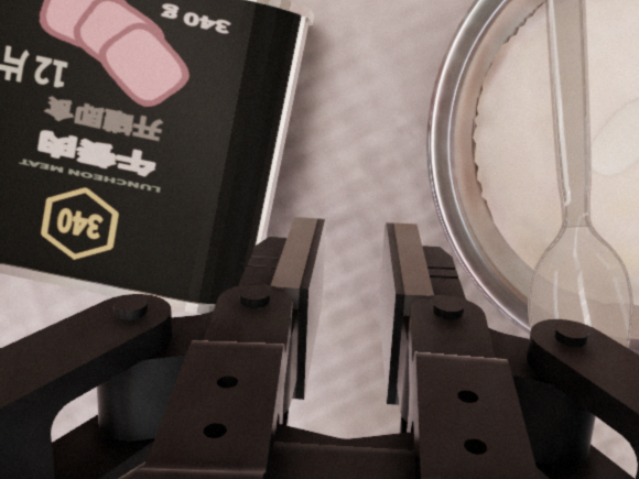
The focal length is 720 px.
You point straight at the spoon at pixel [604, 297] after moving 2.8 inches right and 1.2 inches down.
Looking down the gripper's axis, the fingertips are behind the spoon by 2.0 inches.
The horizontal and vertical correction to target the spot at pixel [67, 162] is 3.2 inches left and 0.4 inches up.
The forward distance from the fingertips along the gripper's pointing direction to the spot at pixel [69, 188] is 2.0 inches.
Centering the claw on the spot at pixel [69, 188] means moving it 3.2 inches left and 0.1 inches up.
